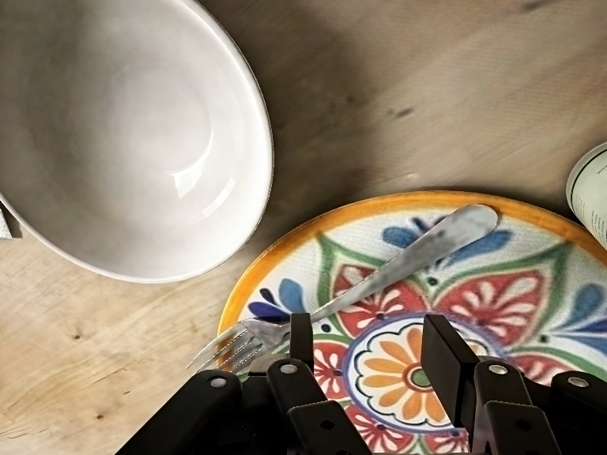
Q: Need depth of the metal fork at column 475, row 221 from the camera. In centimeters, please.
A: 21.8
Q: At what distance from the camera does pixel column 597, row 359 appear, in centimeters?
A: 25.0
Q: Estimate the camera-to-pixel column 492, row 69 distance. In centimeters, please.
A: 20.4
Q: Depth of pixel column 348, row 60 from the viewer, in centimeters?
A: 21.2
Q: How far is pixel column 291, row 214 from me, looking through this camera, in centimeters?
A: 25.4
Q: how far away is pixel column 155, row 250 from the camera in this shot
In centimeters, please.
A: 23.8
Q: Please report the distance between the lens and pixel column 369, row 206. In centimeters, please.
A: 22.5
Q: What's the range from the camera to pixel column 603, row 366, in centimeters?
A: 25.1
